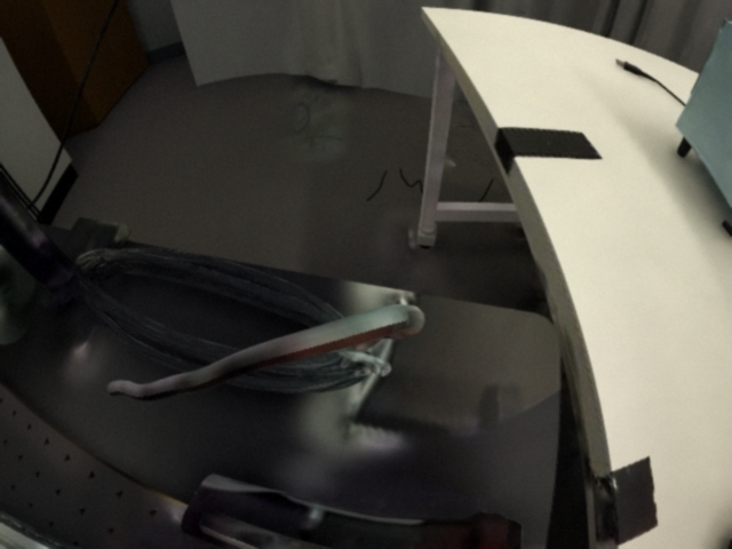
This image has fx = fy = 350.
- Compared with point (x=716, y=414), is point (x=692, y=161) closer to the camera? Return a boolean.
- False
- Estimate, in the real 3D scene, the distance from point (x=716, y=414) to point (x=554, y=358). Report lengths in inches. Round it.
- Approx. 6 inches.
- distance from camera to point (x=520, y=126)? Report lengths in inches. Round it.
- Approx. 13 inches.
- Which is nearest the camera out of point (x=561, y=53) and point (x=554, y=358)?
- Point (x=554, y=358).
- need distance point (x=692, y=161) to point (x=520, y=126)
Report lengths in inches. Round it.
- Approx. 11 inches.
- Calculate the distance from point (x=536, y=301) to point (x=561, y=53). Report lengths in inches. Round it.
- Approx. 32 inches.
